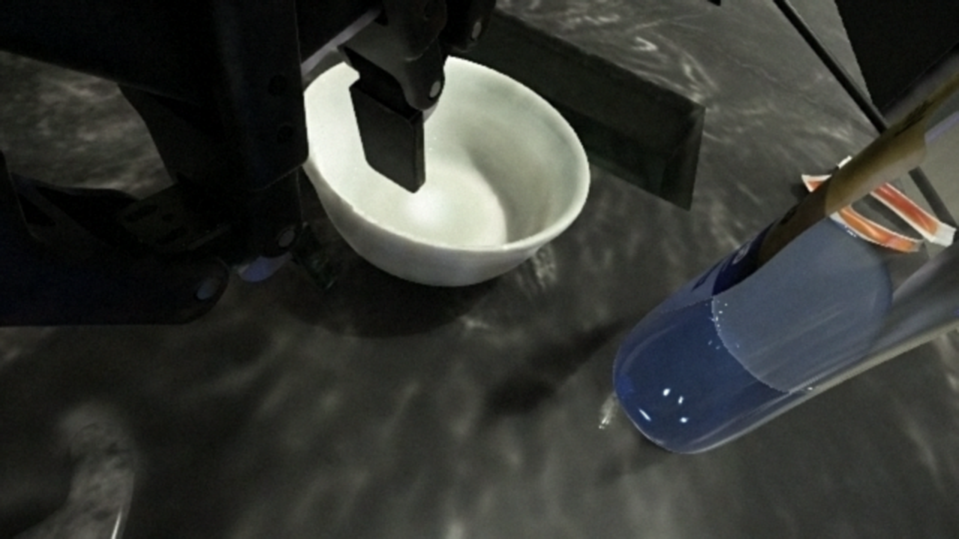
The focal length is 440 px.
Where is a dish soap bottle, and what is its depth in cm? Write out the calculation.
Location: (748, 361)
Edges: (774, 220), (885, 360)
Size in pixels = √((885 − 774)² + (360 − 220)²) = 179 px
True size ≈ 4.5 cm
Distance = focal length × true size ÷ size in pixels = 440 × 4.5 ÷ 179 = 11.1 cm
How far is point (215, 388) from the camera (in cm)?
14.8
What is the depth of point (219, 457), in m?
0.137
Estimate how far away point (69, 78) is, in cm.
21.2
